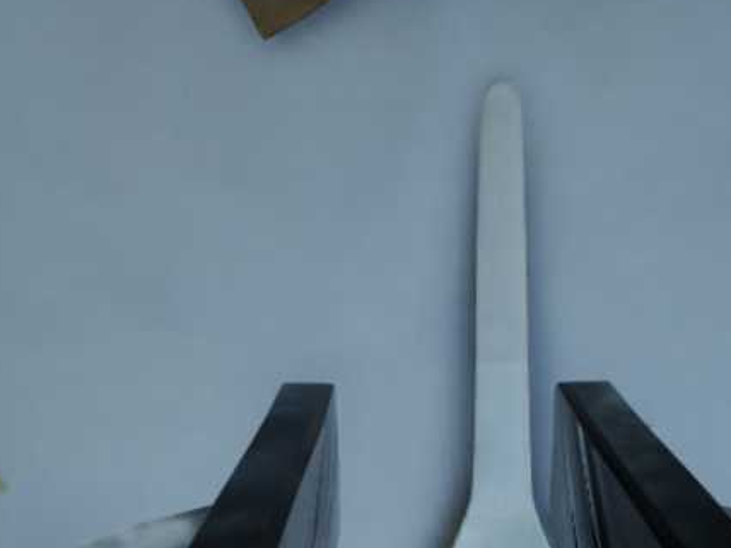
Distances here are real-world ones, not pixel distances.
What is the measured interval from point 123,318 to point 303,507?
98mm

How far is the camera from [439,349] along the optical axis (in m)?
0.130

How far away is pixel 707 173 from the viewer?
117mm

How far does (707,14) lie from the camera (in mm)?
110

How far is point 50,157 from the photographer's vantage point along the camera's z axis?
0.130m

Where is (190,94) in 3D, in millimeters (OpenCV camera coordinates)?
(-36, -37, 124)

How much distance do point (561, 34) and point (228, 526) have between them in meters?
0.109

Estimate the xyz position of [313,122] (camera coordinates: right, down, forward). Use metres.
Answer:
(-0.010, -0.032, 0.123)

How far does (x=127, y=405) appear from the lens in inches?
5.54

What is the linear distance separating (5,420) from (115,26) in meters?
0.095

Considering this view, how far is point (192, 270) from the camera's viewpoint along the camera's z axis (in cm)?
13.2

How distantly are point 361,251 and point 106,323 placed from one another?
6.1 cm

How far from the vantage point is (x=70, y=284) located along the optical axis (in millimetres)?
136

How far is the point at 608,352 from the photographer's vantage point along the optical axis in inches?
4.99

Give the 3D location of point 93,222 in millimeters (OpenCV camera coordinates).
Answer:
(-59, -11, 132)

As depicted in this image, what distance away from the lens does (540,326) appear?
0.417 feet
